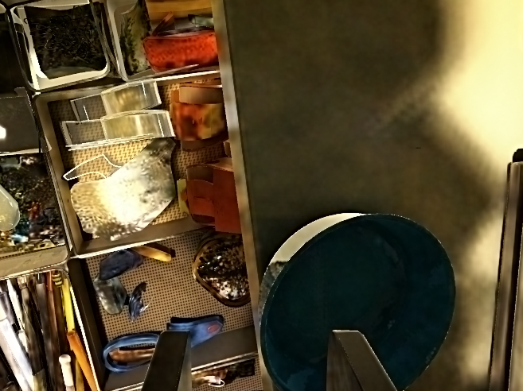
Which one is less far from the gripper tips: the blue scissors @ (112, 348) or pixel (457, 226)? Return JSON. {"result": "pixel (457, 226)"}
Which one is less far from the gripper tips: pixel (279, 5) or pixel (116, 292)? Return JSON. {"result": "pixel (279, 5)"}
